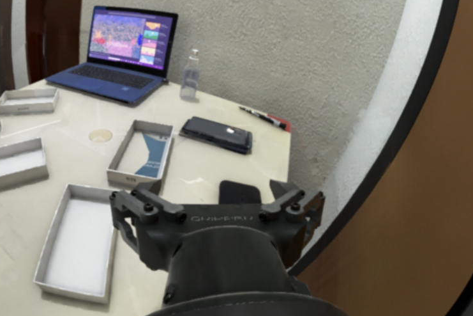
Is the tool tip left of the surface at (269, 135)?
Yes.
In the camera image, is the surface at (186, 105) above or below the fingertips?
In the camera image, the surface at (186, 105) is above the fingertips.
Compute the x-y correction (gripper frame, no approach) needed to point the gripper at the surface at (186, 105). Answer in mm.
In the end effector's frame, pointing the fingers straight at the surface at (186, 105) calls for a shift of 65 mm left and 70 mm up.
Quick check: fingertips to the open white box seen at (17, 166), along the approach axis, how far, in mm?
94 mm in the pointing direction.
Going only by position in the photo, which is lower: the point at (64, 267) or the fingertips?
The point at (64, 267) is lower in the photo.
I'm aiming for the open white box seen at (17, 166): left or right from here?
Left for the open white box seen at (17, 166).
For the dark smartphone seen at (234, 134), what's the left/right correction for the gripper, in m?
About 0.056 m right, I think.
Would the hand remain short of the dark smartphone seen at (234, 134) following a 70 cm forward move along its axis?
No.
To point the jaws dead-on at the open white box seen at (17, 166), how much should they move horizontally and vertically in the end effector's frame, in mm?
The gripper should go 347 mm left and 26 mm down.
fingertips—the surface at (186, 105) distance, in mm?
Estimated at 448 mm.
